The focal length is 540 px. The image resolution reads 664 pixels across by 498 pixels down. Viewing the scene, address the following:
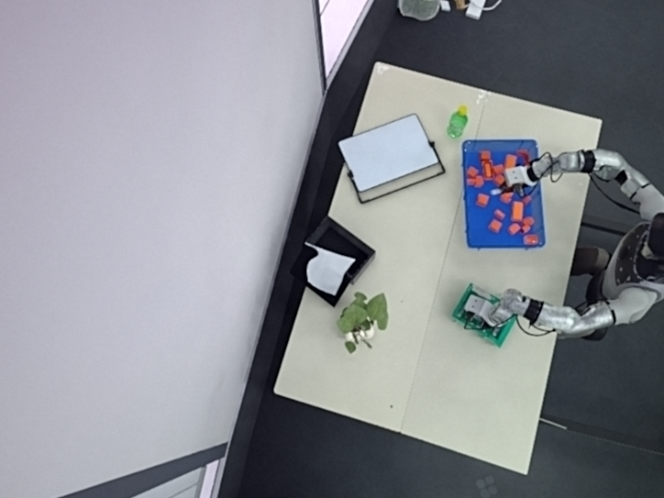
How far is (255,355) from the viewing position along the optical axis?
2070 millimetres

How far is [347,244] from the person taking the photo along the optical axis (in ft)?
5.840

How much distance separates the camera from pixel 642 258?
1.417m

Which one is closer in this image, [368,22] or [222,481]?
[222,481]

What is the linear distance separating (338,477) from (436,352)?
970 millimetres

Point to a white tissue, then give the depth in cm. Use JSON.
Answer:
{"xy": [319, 269], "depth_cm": 168.6}

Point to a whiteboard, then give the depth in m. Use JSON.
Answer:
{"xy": [367, 162], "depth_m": 1.855}

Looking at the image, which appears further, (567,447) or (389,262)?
(567,447)

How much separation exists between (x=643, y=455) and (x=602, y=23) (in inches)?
85.35

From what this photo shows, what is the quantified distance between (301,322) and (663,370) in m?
1.753

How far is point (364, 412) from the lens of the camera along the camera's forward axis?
1635 millimetres

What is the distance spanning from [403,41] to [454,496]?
2.254 m

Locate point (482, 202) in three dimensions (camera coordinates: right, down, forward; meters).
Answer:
(0.499, -0.153, 1.777)

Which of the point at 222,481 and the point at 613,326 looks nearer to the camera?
the point at 222,481

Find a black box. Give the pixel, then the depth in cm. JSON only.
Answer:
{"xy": [328, 240], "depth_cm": 178.6}

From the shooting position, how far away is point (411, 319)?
1708mm

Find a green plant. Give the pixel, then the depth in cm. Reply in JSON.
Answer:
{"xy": [359, 316], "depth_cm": 144.5}

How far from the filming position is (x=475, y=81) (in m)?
2.803

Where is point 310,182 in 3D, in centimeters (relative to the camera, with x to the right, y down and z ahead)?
(-9.6, -29.6, 243.1)

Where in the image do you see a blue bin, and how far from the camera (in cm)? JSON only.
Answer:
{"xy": [473, 224], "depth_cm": 178.2}

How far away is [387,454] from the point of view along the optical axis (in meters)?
2.320

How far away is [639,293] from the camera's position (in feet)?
4.572
